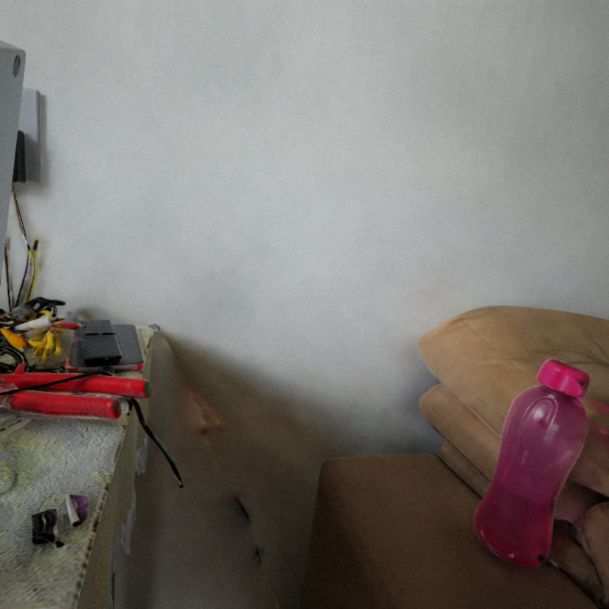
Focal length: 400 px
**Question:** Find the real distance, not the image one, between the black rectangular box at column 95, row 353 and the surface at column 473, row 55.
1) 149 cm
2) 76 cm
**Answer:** 2)

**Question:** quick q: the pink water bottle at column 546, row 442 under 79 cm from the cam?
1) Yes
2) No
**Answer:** 1)

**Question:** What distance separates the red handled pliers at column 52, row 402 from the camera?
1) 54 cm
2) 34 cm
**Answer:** 2)

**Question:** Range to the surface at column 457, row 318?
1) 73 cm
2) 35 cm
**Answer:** 1)

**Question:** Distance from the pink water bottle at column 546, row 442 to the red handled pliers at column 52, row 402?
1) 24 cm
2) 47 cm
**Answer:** 2)

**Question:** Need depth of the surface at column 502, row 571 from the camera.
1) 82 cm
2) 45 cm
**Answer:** 2)

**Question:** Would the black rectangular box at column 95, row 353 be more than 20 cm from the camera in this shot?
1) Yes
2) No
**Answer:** 1)

